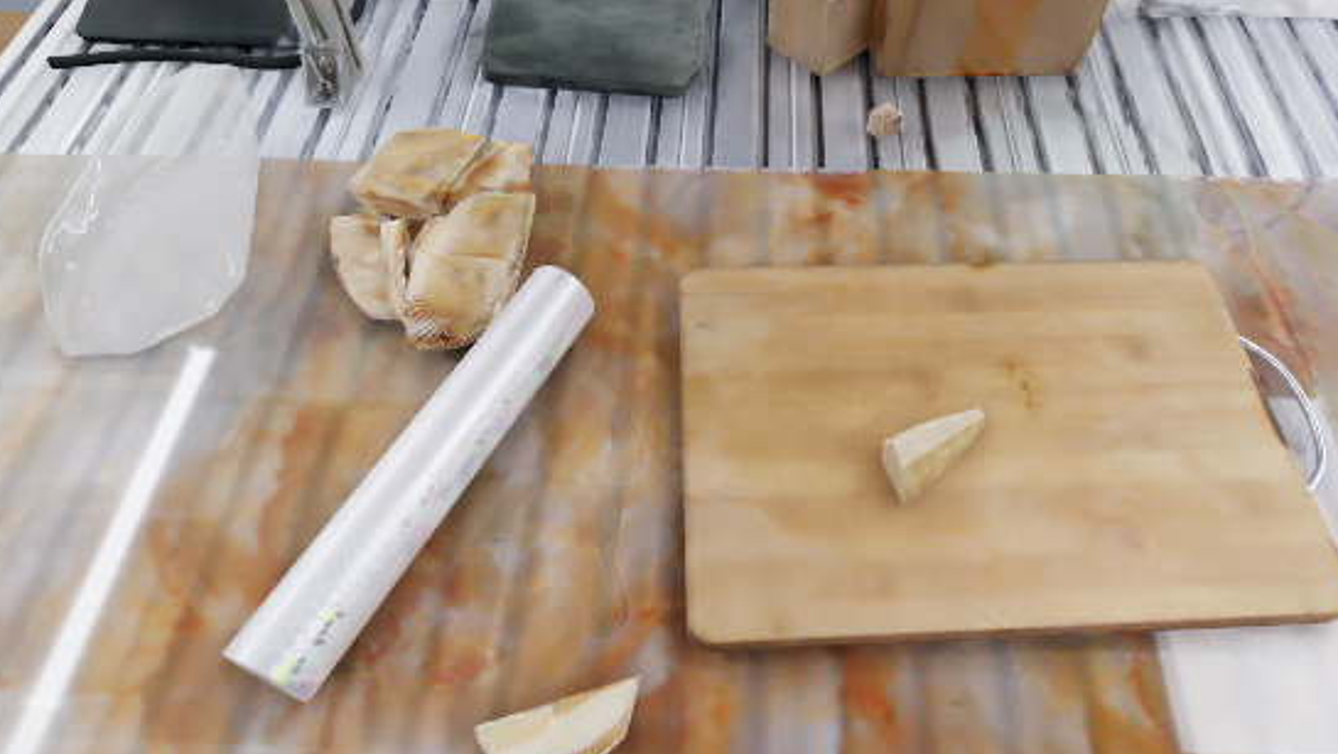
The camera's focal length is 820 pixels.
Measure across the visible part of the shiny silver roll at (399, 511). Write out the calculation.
Physical size ≈ 25.6 cm
Endpoints: (262, 680), (584, 287)
Size in pixels = √((584 − 262)² + (680 − 287)²) = 508 px
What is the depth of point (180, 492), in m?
0.435
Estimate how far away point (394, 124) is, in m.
0.590
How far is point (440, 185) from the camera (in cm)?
48.9
